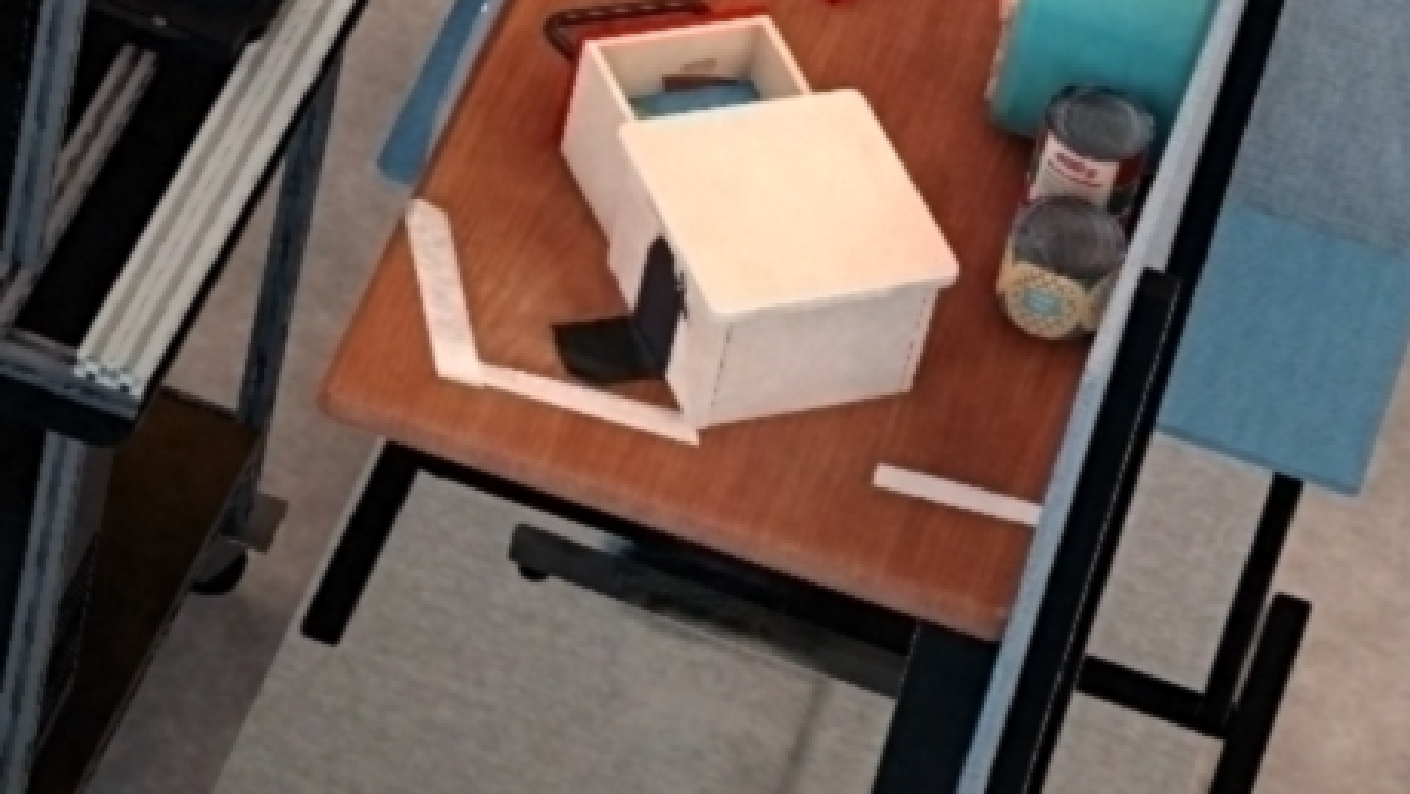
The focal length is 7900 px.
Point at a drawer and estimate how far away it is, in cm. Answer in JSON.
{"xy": [614, 68], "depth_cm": 445.9}
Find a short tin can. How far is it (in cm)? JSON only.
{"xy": [1077, 252], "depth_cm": 444.6}
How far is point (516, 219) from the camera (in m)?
4.45
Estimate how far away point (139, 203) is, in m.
4.45
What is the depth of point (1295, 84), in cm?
482.5
